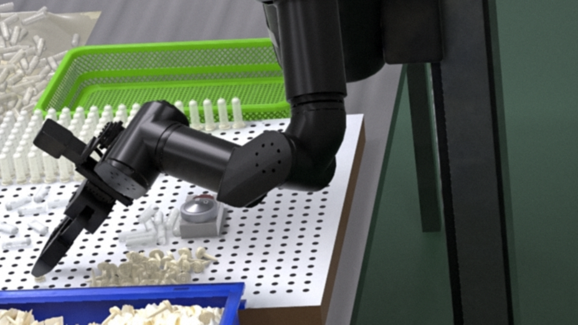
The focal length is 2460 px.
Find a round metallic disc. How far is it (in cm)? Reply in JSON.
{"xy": [207, 208], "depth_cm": 379.1}
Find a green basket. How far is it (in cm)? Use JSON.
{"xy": [168, 83], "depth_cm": 447.9}
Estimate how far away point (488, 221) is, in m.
3.726
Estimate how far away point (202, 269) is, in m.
3.685
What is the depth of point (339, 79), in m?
3.356
